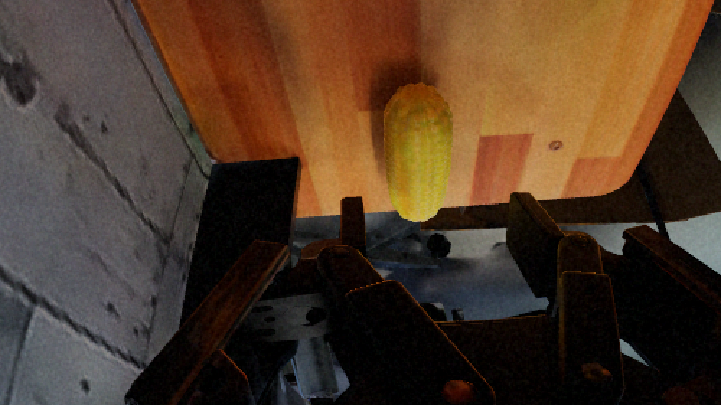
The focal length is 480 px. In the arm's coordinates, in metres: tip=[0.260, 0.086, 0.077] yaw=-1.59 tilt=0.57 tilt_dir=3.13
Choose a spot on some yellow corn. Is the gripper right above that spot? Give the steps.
Yellow corn: pixel (410, 124)
Going straight down, the gripper lands at: (425, 141)
Offset right in the picture ≈ -0.006 m
Offset up in the picture ≈ 0.007 m
Picture right, in the arm's axes = (cos(yaw), sin(yaw)) = (cos(-1.59), sin(-1.59)) = (-0.019, -1.000)
Picture up, in the arm's axes = (-sin(yaw), cos(yaw)) = (1.000, -0.019)
Move = offset right × picture right + offset up × picture up = -0.006 × (-0.019, -1.000) + 0.007 × (1.000, -0.019) = (0.007, 0.006) m
New position = tip + move = (0.260, 0.086) + (0.007, 0.006) = (0.267, 0.092) m
Length of the move = √(0.007² + 0.006²) = 0.009 m
Lined up (within 0.02 m)? 0.009 < 0.02, so yes
